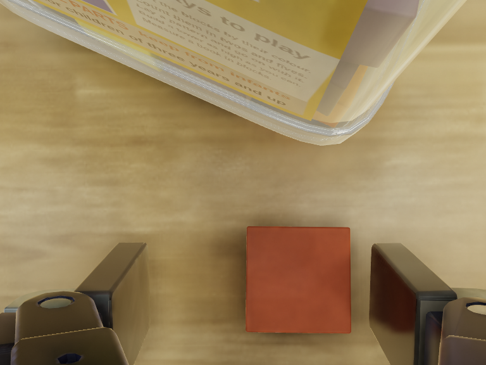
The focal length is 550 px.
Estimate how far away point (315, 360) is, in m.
0.155
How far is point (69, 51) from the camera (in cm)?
16.5
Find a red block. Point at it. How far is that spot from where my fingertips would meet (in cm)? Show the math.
Where the fingertips would meet: pixel (259, 284), depth ≈ 13.5 cm
Red block: pixel (301, 280), depth ≈ 13.2 cm
Ahead = object depth − fingertip depth = 13.2 − 13.5 = -0.3 cm
Right of the fingertips ≈ 1.0 cm
Down from the fingertips ≈ -0.2 cm
Straight-line distance = √(ahead² + right² + down²) = √((-0.3)² + 1.0² + (-0.2)²) = 1.1 cm
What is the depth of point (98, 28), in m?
0.133
